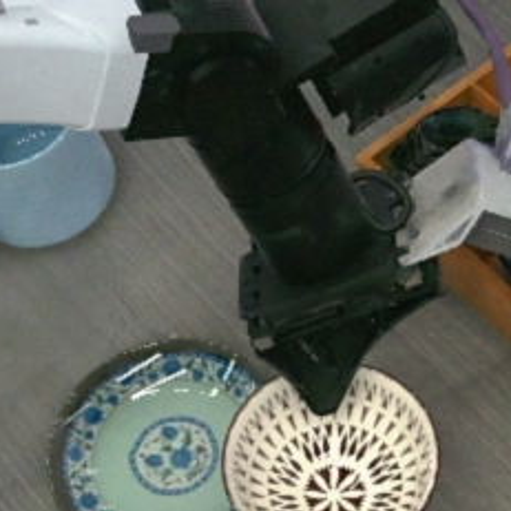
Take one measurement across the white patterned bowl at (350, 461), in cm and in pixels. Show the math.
Actual size: about 11.5 cm
Edges: (223, 481), (442, 453)
Apparent size = sqrt((442 - 223)^2 + (481 - 453)^2) = 221 px
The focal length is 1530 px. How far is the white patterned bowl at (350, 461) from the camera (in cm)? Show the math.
Depth = focal length * actual size / apparent size = 1530 * 11.5 / 221 = 79.6 cm
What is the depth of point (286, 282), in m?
0.760
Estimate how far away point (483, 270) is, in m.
0.905
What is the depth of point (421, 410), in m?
0.804
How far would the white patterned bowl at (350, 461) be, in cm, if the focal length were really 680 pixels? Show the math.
Depth = focal length * actual size / apparent size = 680 * 11.5 / 221 = 35.4 cm
